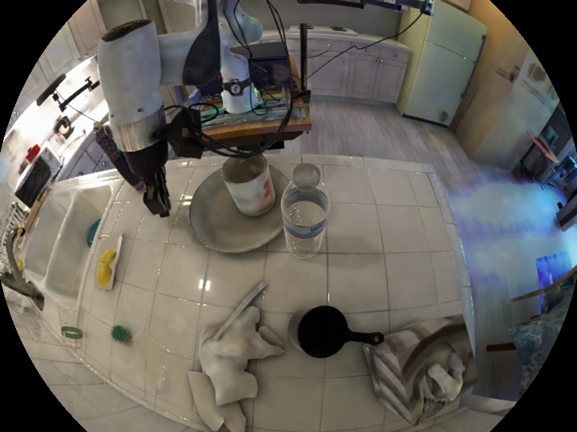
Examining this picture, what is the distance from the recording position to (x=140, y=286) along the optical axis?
1.103 feet

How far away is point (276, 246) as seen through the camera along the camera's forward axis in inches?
14.81

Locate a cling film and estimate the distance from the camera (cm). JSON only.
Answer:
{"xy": [158, 351], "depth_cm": 26.8}

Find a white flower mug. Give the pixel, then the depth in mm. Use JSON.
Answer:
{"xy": [247, 184], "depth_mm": 320}

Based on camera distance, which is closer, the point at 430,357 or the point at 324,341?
the point at 430,357

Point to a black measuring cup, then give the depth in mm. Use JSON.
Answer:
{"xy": [319, 342], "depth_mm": 279}

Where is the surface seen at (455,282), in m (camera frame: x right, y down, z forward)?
(0.349, 0.139, 0.308)

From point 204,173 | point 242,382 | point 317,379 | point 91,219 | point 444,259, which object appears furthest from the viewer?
point 91,219

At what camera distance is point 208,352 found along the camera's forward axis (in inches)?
10.61

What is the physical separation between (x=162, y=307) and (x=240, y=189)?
0.913 ft

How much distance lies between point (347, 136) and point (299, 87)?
1.11 meters

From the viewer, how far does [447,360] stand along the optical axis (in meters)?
0.15

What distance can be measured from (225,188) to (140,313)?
0.34 meters

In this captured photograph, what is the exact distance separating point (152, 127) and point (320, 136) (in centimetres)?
189.8

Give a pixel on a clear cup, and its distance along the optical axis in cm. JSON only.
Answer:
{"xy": [81, 313], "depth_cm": 25.8}

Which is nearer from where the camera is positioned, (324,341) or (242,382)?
(242,382)

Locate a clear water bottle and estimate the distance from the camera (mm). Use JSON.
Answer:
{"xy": [298, 204], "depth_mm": 224}

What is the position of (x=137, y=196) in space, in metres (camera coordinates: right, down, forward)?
(-0.426, -0.056, 0.464)

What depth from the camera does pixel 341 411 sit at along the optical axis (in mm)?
215

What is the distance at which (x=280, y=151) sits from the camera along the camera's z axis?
183.0cm

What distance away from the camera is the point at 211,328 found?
297mm

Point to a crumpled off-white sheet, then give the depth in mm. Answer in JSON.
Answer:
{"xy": [222, 355], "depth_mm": 255}

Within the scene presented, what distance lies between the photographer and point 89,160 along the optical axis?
2.769 feet
